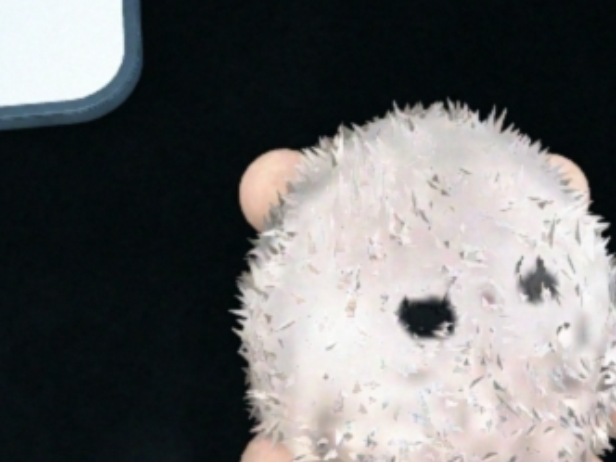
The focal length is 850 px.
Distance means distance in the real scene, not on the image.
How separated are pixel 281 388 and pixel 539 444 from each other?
4.2 cm

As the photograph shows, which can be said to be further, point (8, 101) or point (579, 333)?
point (8, 101)

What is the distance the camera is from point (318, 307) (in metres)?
0.135

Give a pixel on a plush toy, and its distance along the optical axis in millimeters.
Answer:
[448,357], 132 millimeters

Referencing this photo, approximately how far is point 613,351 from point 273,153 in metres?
0.069

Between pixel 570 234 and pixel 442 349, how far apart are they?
1.24 inches

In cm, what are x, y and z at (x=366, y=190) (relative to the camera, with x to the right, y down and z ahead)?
(1.0, -0.7, 14.1)

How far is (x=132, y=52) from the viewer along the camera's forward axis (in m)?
0.187

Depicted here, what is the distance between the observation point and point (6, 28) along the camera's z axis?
18.9 centimetres

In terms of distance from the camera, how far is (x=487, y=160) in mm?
144

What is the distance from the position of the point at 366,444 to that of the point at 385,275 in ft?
0.086

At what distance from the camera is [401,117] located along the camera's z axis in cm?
14.9

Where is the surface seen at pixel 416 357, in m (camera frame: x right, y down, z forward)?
(0.017, 0.020, 0.131)

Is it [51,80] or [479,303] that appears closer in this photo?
[479,303]

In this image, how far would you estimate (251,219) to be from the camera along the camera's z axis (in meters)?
0.157

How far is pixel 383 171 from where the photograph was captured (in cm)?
14.2

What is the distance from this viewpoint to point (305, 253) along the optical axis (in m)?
0.140
